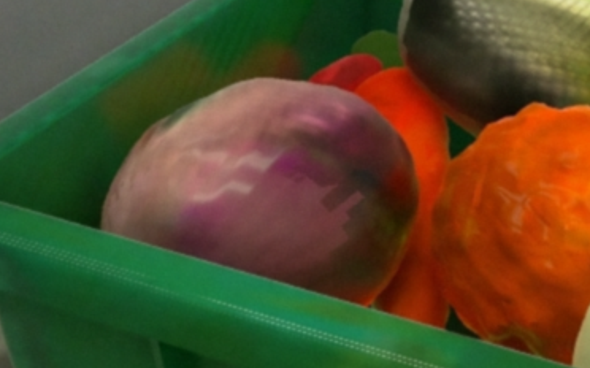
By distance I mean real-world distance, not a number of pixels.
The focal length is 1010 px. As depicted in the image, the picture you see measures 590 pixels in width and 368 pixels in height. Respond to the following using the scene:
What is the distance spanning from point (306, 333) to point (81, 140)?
100 mm

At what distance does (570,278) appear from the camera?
0.211 metres

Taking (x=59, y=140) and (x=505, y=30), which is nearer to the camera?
(x=59, y=140)

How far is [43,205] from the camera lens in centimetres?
24.1

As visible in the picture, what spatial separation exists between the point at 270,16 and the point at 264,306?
168 mm

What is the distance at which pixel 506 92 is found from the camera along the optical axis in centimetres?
28.4

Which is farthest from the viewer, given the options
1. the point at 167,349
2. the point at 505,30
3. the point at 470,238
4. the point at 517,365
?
the point at 505,30

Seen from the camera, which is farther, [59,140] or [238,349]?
[59,140]

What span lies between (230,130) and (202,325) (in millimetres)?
55

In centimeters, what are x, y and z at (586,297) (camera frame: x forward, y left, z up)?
(21.2, -6.2, -2.4)

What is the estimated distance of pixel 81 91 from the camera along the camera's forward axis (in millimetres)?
251

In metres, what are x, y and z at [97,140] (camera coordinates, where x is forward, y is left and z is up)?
(0.256, 0.049, 0.011)

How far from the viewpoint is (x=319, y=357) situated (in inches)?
6.85

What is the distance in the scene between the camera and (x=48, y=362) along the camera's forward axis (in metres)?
0.230

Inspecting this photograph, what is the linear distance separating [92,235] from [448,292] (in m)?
0.086

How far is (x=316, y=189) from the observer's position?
0.717ft

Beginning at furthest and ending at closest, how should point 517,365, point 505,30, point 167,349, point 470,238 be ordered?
point 505,30 → point 470,238 → point 167,349 → point 517,365

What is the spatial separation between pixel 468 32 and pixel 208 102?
92 mm

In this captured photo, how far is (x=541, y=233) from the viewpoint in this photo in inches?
8.53

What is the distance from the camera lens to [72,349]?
22.3 centimetres

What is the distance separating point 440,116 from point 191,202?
0.121 metres

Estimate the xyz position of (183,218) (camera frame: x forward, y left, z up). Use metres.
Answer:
(0.216, 0.024, -0.007)
